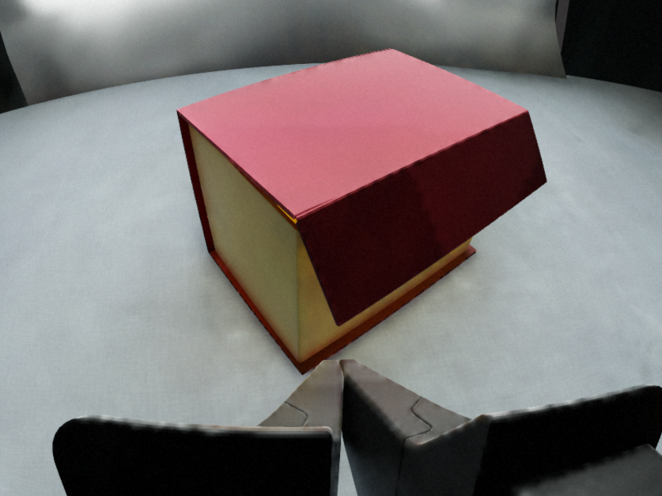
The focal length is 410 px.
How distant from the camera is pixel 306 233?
122 mm

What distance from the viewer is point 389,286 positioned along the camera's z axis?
0.139 meters

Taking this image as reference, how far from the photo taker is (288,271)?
151 millimetres

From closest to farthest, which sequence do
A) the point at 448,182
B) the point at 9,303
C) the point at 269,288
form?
the point at 448,182, the point at 269,288, the point at 9,303

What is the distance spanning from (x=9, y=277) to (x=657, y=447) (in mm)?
423

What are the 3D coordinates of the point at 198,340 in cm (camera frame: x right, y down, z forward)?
(-6.9, 4.9, 20.6)

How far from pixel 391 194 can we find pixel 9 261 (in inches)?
10.42

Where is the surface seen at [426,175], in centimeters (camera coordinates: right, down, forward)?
(3.5, -2.6, 14.6)

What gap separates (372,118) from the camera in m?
0.165

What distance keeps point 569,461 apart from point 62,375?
229mm

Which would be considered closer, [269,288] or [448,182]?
[448,182]

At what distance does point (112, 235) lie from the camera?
0.251m

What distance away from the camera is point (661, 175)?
0.352 m

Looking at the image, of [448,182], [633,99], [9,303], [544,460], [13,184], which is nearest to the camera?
[544,460]

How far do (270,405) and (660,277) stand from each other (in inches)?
11.79

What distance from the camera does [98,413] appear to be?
0.564ft

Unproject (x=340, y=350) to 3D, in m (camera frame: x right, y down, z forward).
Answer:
(0.005, 0.053, 0.207)

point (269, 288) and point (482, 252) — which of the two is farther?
point (482, 252)

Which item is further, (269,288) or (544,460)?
(269,288)

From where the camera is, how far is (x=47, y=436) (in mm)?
159

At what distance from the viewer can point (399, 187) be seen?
13.9 centimetres

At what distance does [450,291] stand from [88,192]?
0.269 m

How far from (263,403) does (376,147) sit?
0.127 metres
